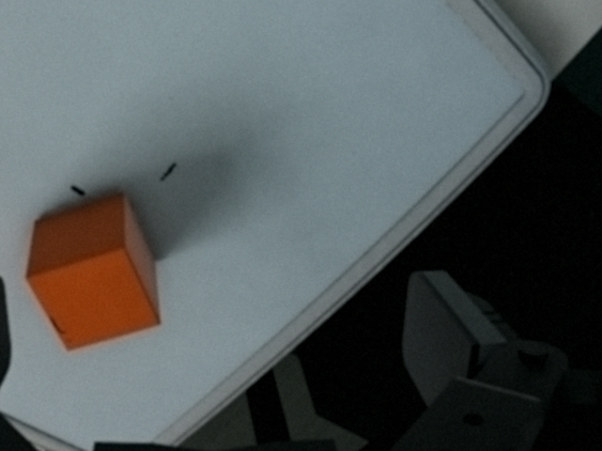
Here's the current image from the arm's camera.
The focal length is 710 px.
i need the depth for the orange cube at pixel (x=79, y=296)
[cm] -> approximately 32 cm
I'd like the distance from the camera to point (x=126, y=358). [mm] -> approximately 411 mm
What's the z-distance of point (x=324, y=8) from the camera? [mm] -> approximately 320 mm
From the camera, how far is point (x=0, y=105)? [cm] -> approximately 31 cm
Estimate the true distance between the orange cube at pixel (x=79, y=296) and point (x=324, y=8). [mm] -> approximately 176 mm
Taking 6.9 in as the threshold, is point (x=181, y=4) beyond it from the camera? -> yes
